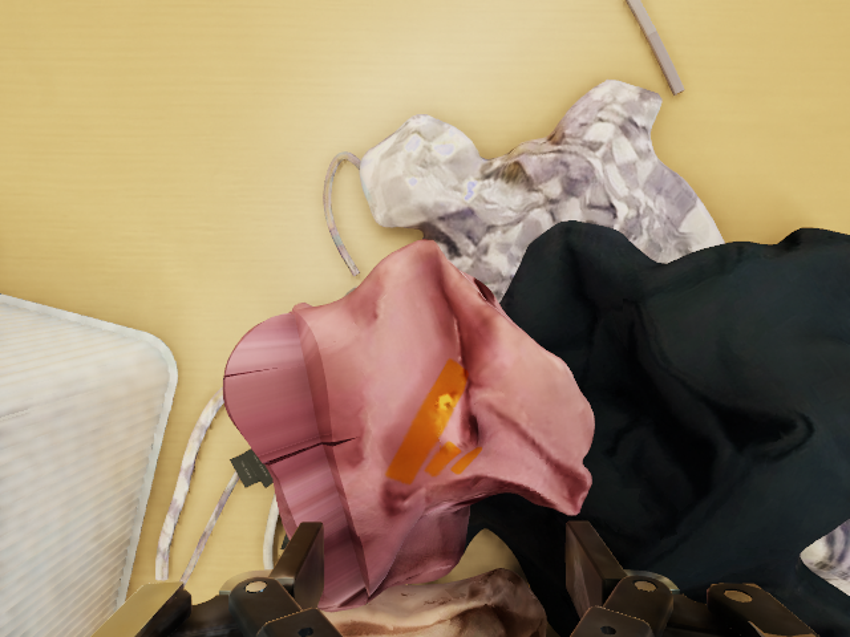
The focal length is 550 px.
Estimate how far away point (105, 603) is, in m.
0.32
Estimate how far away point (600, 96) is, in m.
0.30
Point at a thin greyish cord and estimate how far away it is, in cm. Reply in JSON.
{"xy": [671, 81], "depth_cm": 31.1}
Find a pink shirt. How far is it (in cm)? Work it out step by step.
Location: (404, 457)
Opposite edges: (273, 481), (549, 352)
Size in the image = sqrt((549 - 273)^2 + (481 - 352)^2) = 305 px
True size: about 12.2 cm
Depth = focal length * true size / size in the image = 550 * 12.2 / 305 = 22.0 cm
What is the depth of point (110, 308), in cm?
32.4
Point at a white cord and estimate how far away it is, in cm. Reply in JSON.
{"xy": [267, 542], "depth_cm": 31.8}
